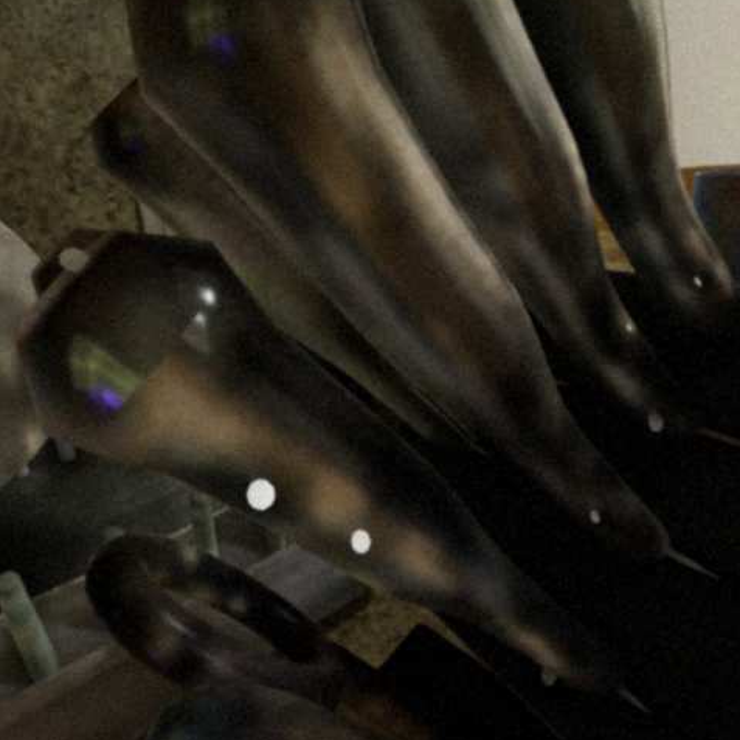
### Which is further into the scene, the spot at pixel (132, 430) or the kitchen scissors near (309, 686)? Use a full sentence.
Comparing the kitchen scissors near (309, 686) and the spot at pixel (132, 430), the more distant object is the kitchen scissors near (309, 686).

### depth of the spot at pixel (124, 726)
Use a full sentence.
From where the picture was taken, the spot at pixel (124, 726) is about 22.0 centimetres away.

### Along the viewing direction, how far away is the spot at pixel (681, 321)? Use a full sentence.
The spot at pixel (681, 321) has a depth from the camera of 12.3 centimetres.

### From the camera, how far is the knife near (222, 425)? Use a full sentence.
Relative to the camera, the knife near (222, 425) sits at a depth of 3.8 centimetres.

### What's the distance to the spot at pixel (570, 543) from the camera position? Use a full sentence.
The spot at pixel (570, 543) is at a depth of 11.7 centimetres.

